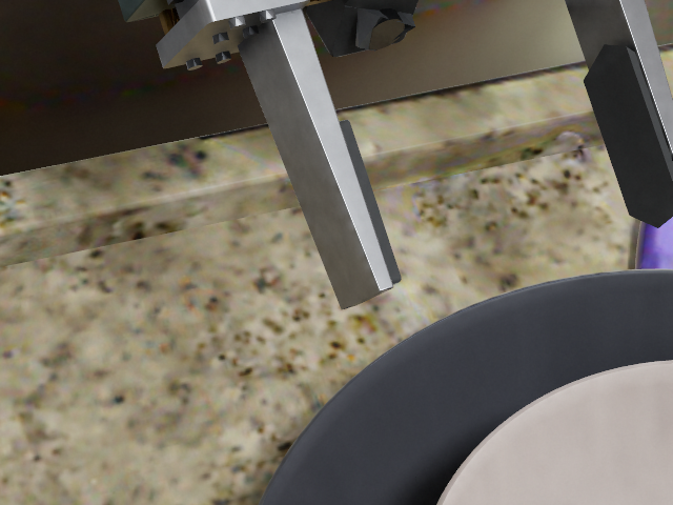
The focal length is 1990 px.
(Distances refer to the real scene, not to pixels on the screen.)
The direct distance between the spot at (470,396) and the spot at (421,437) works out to 0.7 in.
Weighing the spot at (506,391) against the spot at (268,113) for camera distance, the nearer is the spot at (268,113).
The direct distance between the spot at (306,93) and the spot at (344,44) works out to 2.8 in.
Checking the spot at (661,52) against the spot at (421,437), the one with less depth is the spot at (421,437).
